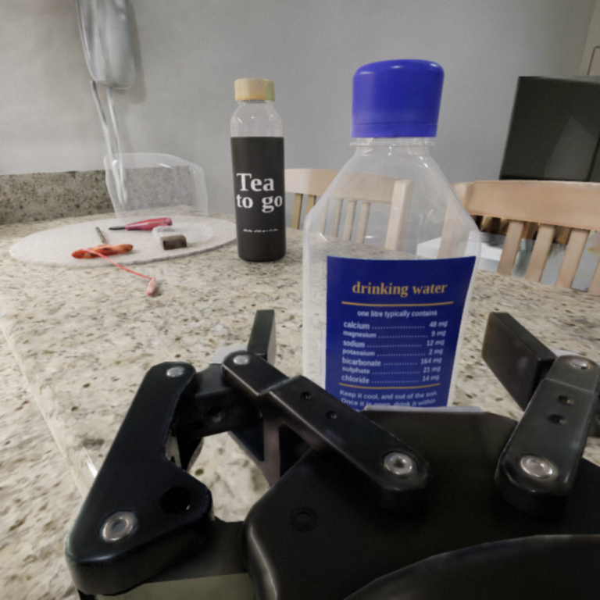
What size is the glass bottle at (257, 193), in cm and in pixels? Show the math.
Actual span ≈ 20.5 cm
Edges: (256, 99), (259, 262)
Apparent span = sqrt((259 - 256)^2 + (262 - 99)^2) = 163 px
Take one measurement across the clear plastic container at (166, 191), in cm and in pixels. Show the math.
Actual span ≈ 19.7 cm
Edges: (107, 187), (207, 187)
Apparent span = 207 - 107 = 100 px
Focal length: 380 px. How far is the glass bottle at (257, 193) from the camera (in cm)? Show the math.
Distance from the camera = focal length * actual span / apparent span = 380 * 20.5 / 163 = 47.8 cm
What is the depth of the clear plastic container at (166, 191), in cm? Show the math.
Distance from the camera = focal length * actual span / apparent span = 380 * 19.7 / 100 = 74.9 cm
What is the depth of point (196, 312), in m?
0.38
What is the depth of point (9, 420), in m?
0.41
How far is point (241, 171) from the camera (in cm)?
49.1
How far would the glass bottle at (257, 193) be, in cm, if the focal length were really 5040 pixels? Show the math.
Distance from the camera = focal length * actual span / apparent span = 5040 * 20.5 / 163 = 633.9 cm
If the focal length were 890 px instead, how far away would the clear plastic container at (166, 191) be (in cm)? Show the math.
Distance from the camera = focal length * actual span / apparent span = 890 * 19.7 / 100 = 175.3 cm
